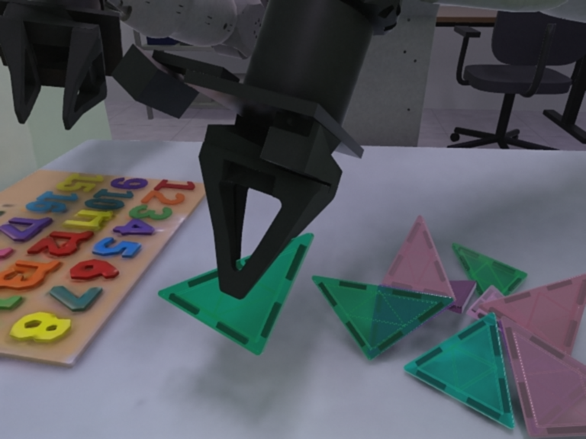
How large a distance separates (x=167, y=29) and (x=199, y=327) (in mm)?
417

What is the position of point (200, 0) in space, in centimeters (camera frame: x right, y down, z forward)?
(-12.9, -30.4, 61.0)

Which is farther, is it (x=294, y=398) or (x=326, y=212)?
(x=326, y=212)

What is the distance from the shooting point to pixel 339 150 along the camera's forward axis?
0.265 meters

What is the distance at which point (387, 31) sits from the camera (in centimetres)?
23.1

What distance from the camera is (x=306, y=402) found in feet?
0.917

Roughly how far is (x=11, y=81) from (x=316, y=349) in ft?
0.986

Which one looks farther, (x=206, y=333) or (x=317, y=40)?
(x=206, y=333)

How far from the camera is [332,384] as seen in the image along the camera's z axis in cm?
29.2

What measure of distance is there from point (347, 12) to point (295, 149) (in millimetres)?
75

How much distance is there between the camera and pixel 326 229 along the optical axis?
1.516 ft

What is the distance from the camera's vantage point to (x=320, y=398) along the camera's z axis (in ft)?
0.925

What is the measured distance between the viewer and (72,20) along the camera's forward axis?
0.363 m

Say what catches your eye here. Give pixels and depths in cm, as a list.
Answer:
- green triangle tile (206, 301): 24.4 cm
- pink triangle tile (565, 410): 24.7 cm

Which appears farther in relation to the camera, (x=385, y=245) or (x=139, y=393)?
(x=385, y=245)

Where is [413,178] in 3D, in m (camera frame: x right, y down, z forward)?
(0.157, -0.053, 0.572)

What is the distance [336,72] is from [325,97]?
13 millimetres

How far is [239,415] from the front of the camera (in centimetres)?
27.2
